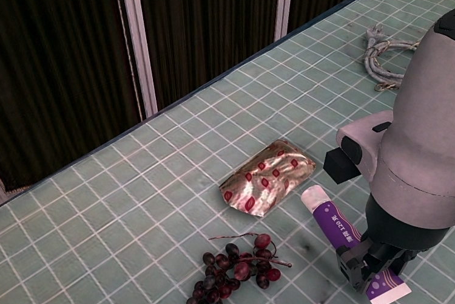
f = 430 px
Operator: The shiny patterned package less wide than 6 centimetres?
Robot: no
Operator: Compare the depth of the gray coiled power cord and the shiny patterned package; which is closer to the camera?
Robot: the shiny patterned package
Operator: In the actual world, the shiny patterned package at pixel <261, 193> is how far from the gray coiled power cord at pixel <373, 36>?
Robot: 50 centimetres
